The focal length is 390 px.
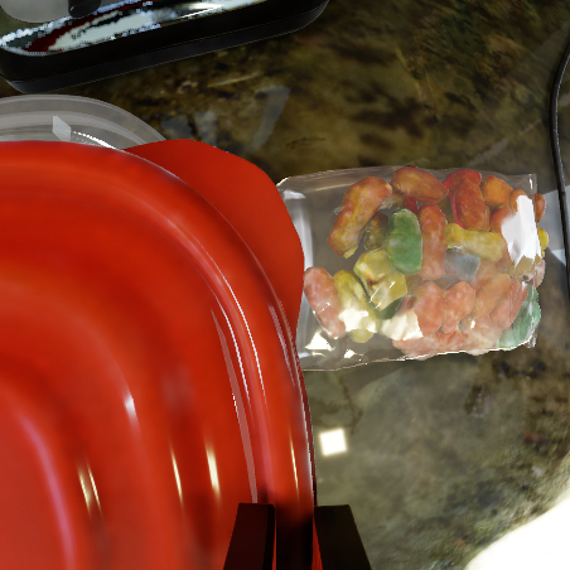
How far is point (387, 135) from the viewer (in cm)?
16.4

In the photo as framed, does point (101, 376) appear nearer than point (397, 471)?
Yes

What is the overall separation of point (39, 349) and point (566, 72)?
0.968 ft

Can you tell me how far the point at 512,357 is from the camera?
0.17m

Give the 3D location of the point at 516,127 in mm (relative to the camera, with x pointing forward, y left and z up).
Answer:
(171, -124, 84)

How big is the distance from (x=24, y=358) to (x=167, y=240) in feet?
0.12

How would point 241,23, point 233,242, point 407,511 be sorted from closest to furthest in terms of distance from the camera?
1. point 233,242
2. point 241,23
3. point 407,511

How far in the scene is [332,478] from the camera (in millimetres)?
157

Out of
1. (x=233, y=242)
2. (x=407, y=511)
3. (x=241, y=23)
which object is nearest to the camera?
(x=233, y=242)

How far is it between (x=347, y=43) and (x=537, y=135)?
11.5 cm

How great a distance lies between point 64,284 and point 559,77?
10.42 inches

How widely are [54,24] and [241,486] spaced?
0.17 m

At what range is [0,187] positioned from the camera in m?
0.06

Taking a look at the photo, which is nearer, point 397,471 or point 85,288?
point 85,288

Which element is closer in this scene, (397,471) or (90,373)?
(90,373)

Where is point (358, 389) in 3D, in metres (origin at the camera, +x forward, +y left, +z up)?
(0.159, -0.031, -0.044)

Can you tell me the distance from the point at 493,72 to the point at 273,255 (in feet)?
0.64

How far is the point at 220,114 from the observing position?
6.24 inches

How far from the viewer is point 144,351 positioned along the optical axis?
0.06 meters

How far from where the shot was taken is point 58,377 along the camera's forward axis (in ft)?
0.21

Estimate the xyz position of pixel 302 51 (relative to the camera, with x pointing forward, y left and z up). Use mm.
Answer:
(163, -8, 112)

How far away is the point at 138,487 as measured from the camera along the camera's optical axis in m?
0.06

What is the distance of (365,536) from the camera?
157mm
